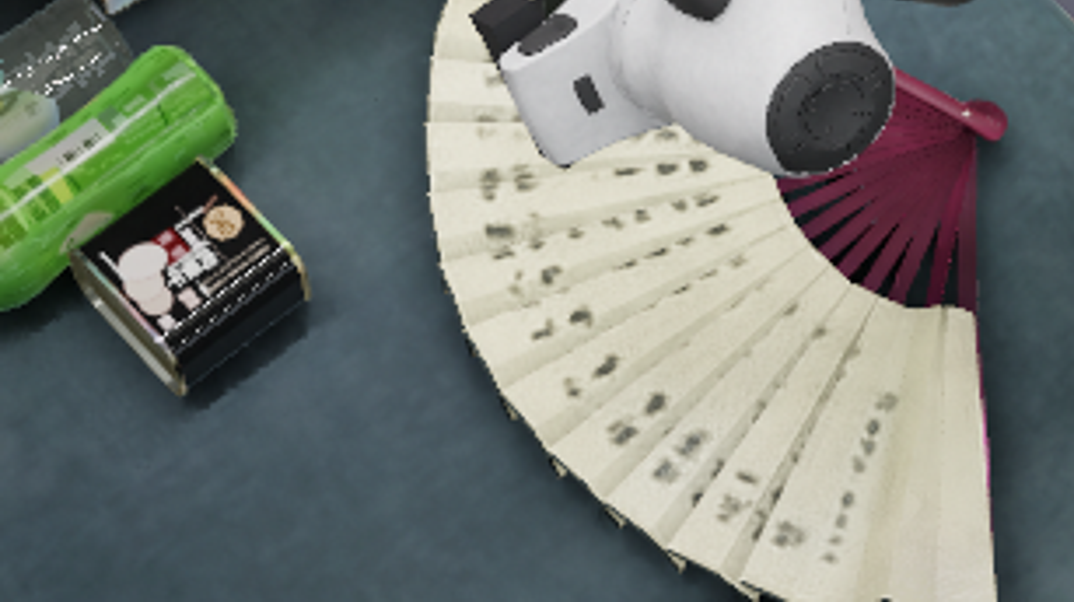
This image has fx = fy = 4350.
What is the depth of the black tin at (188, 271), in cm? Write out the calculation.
Physical size: about 9.6 cm
Opposite edges: (137, 203), (244, 345)
Size in the image = sqrt((244 - 137)^2 + (345 - 203)^2) = 178 px
Depth = focal length * physical size / size in the image = 4350 * 9.6 / 178 = 234.6 cm
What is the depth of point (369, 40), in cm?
244.8
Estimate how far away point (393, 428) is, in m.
2.328
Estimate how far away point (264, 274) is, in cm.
231.2
